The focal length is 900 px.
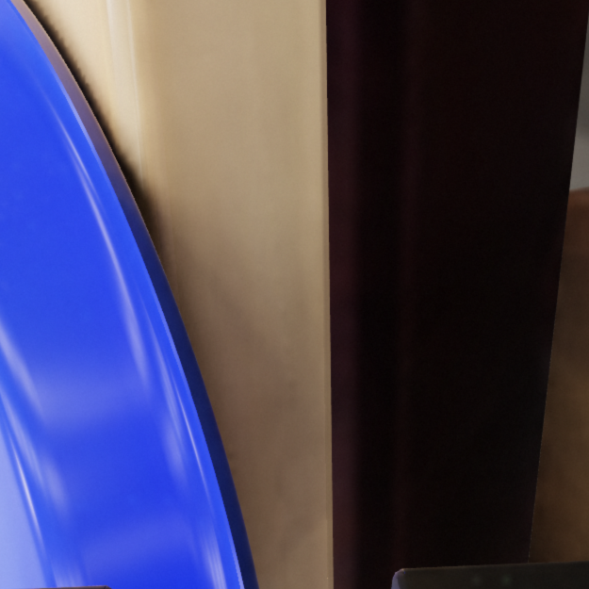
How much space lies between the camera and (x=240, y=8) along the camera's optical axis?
13.3cm

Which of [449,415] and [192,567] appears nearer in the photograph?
[192,567]

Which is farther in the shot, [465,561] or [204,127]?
[465,561]

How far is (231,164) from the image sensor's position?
0.466 feet

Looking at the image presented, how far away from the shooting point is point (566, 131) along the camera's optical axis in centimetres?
20.9

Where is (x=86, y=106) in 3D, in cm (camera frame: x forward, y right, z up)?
(13.5, -3.1, 2.9)

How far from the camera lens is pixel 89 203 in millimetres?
143

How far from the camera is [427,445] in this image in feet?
0.740

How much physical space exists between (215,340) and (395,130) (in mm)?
60

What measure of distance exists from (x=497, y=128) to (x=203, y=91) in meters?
0.085

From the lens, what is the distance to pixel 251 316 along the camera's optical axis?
15.6 centimetres

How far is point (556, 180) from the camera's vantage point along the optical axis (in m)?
0.213

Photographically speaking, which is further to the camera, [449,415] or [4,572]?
[449,415]

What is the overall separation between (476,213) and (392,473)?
67 mm

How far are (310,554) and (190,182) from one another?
88 millimetres

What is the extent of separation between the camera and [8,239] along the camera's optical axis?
14.3 cm

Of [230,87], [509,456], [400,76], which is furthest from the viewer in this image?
[509,456]

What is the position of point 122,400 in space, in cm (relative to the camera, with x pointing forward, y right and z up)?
(13.9, -2.7, -1.6)

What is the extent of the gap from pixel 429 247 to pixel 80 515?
9.8 centimetres

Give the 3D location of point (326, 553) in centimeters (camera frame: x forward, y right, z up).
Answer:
(19.1, 0.7, -5.4)

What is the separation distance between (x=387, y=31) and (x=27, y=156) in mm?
72

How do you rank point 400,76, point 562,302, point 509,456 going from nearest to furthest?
point 400,76
point 509,456
point 562,302

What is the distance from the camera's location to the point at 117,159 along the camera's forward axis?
136mm
